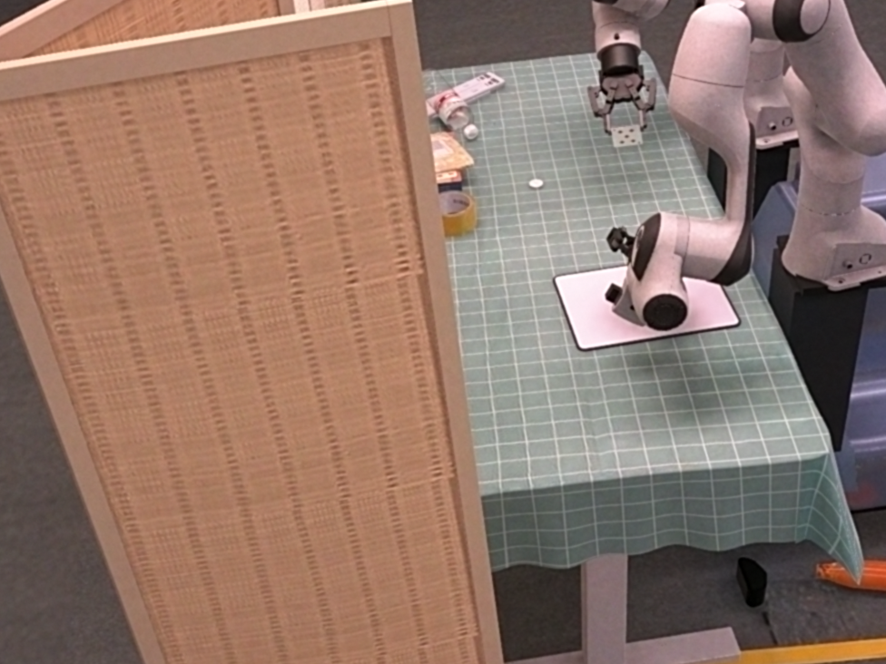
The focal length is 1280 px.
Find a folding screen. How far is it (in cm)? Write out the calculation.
Location: (266, 444)
Edges: (40, 392), (458, 335)
Size in the image = √((458 − 40)² + (392 − 335)²) = 422 px
True size ≈ 47.4 cm
Depth = focal length × true size / size in the image = 1280 × 47.4 / 422 = 143.8 cm
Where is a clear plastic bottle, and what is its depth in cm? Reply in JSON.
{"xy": [439, 88], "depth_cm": 288.2}
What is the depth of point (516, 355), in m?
2.277
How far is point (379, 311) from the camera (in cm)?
144.9
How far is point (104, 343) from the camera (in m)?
1.400
